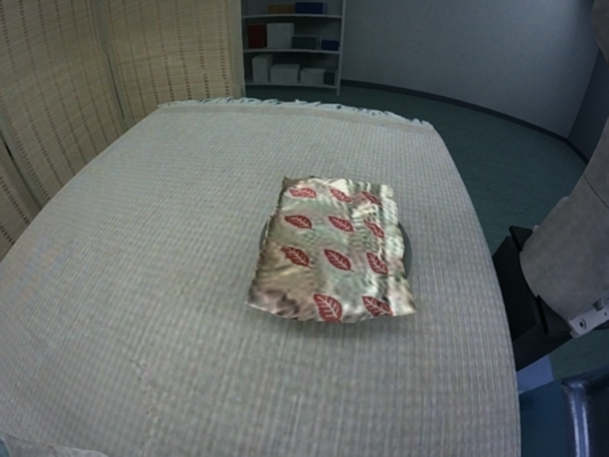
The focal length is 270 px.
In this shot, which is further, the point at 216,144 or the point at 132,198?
the point at 216,144

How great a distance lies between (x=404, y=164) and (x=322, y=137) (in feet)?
0.506

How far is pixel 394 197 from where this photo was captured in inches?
13.98

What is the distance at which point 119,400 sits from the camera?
0.161 metres

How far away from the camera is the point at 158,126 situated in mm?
527

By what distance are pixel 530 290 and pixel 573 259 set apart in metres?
0.073

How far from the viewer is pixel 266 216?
0.322m

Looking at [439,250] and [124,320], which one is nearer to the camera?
[124,320]

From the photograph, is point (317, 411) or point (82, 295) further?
point (82, 295)

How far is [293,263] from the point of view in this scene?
0.644 feet

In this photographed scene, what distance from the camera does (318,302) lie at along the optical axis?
174mm

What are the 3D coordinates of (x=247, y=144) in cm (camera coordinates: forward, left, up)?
(44.9, 10.0, 14.6)

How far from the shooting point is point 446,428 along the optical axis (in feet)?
0.510

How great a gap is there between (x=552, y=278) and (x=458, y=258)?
0.127 metres

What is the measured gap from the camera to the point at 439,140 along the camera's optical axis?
49.5 cm

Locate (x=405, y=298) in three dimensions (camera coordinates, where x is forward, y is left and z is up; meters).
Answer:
(0.177, -0.071, -0.049)

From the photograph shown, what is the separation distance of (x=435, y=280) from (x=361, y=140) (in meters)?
0.304
